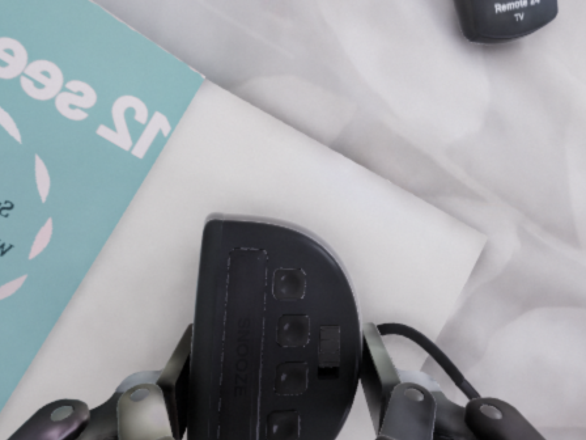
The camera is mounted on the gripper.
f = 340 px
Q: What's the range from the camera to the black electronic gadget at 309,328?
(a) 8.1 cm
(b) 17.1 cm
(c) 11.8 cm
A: c
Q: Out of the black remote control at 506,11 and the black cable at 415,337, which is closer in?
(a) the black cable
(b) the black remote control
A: a
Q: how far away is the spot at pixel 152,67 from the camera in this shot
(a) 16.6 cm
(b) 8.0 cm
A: a
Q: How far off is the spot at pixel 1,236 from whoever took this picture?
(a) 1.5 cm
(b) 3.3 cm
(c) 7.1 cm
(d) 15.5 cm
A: d
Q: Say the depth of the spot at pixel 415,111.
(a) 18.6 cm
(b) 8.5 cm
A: a
